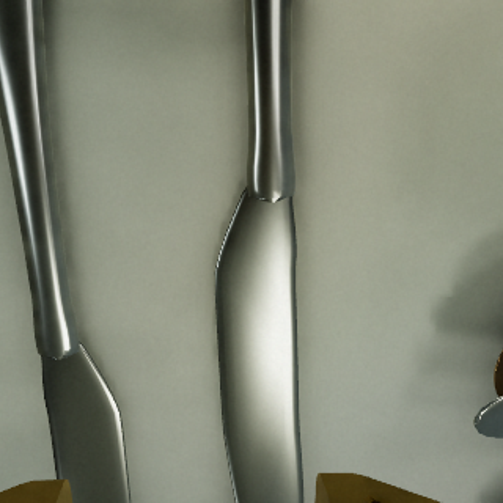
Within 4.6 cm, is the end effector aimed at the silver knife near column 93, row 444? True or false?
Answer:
False
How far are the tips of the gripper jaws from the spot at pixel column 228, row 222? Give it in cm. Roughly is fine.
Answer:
9 cm
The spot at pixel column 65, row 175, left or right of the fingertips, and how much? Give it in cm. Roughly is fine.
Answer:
Left 3 cm
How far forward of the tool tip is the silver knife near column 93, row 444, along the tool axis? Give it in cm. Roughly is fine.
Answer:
8 cm
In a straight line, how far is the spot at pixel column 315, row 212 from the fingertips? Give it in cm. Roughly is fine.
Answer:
9 cm
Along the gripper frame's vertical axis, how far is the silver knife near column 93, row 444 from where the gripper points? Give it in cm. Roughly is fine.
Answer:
Down 6 cm
